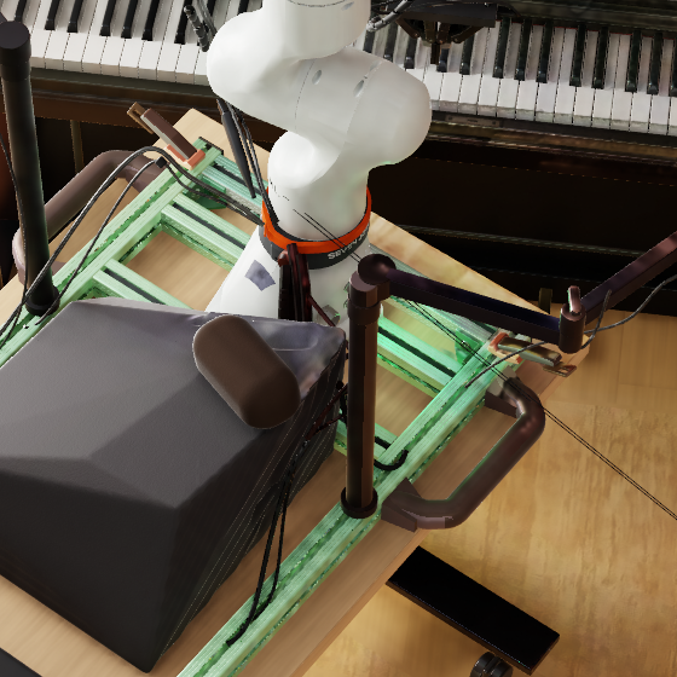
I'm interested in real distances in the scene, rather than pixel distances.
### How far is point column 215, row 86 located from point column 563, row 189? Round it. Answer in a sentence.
In the real scene, point column 215, row 86 and point column 563, row 189 are separated by 4 ft, point to point.

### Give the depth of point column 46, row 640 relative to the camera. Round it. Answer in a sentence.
Point column 46, row 640 is at a depth of 11 ft.

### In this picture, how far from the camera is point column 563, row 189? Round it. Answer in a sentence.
The image puts point column 563, row 189 at a depth of 14 ft.

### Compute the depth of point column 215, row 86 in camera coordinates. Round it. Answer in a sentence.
The distance between the lens and point column 215, row 86 is 11 ft.

